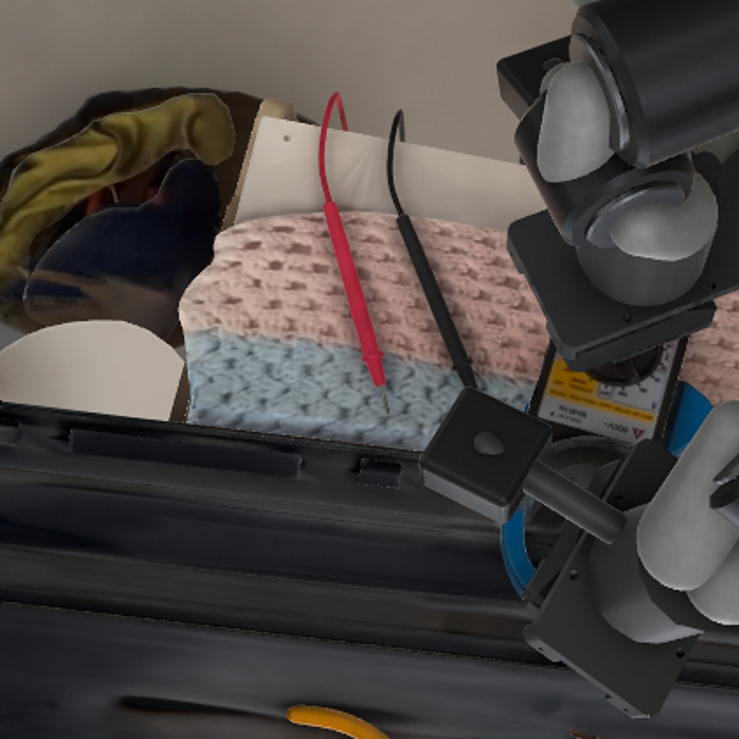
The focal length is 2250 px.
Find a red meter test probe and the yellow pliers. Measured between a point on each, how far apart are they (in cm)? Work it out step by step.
Red meter test probe: at (348, 269), depth ≈ 110.6 cm
Yellow pliers: at (339, 718), depth ≈ 102.7 cm
Difference in the image plane ≈ 20.7 cm
Depth difference = 110.6 - 102.7 = 7.9 cm
Distance = √(difference in the image plane² + depth difference²) = √(20.7² + 7.9²) = 22.2 cm
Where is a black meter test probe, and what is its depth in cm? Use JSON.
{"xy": [427, 276], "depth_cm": 110.6}
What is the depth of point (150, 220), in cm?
179.6
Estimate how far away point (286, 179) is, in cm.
113.1
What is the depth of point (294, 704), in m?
1.038
